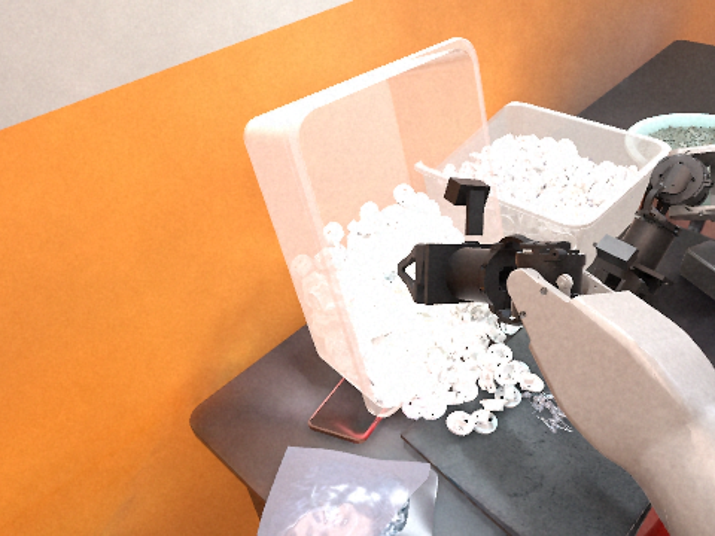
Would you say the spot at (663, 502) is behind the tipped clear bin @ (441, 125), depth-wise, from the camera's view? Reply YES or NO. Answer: NO
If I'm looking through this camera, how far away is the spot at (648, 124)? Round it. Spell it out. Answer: One hundred thirteen centimetres
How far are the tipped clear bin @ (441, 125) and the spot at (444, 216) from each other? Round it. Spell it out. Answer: Fourteen centimetres
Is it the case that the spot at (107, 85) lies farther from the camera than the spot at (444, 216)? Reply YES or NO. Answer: NO
